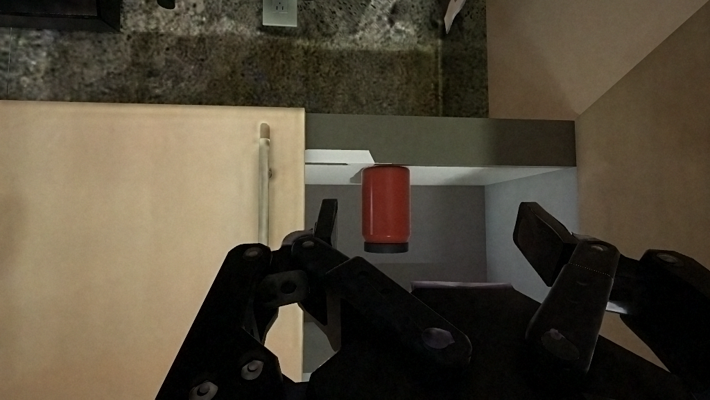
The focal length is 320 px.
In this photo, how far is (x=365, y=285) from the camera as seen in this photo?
8.5 centimetres

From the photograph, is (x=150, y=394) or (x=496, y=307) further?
(x=150, y=394)

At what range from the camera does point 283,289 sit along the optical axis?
11.0 centimetres

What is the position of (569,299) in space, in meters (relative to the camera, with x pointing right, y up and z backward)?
(0.053, -0.025, -0.079)

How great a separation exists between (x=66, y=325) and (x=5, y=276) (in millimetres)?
89

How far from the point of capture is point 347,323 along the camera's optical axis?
0.10 metres

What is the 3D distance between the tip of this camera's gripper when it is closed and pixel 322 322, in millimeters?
85

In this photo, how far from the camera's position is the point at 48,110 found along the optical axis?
384 millimetres

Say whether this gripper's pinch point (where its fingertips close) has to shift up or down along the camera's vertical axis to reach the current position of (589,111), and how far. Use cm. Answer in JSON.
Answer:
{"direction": "up", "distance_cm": 11.6}

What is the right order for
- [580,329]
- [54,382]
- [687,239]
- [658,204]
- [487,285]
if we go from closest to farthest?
[580,329]
[487,285]
[687,239]
[658,204]
[54,382]

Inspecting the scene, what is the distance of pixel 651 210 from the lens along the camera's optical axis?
27.8 cm

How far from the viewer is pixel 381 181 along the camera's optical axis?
44.1cm

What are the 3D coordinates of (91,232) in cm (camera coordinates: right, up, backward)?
(-31.4, -3.9, -38.0)

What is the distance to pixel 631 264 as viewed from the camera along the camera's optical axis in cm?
10.9

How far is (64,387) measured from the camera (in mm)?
367

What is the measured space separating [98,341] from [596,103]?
655 millimetres

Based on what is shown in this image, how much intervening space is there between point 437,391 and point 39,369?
508 mm

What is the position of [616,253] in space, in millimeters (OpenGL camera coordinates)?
(87, -18, -106)

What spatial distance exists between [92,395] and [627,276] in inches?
20.26

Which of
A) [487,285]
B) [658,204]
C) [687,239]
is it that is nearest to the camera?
[487,285]

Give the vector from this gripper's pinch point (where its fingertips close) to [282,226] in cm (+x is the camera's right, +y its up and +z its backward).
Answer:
(-12.6, -2.9, -23.3)

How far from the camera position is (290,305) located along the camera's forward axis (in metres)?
0.40

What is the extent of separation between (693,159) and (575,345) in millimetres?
258

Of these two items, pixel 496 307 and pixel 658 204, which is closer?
pixel 496 307

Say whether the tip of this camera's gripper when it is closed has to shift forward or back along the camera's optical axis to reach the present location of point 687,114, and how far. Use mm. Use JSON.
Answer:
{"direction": "forward", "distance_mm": 63}

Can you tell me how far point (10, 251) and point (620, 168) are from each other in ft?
2.24

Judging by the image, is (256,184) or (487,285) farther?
(256,184)
